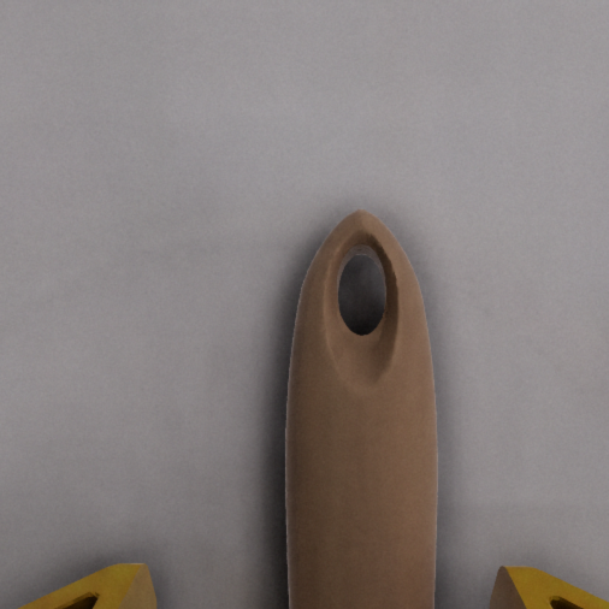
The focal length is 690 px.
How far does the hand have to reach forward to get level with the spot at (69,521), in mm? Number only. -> 13
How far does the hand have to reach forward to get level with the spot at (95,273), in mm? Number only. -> 40
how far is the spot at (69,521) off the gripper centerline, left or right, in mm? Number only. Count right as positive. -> -43
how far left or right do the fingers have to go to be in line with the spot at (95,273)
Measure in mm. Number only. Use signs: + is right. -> -38
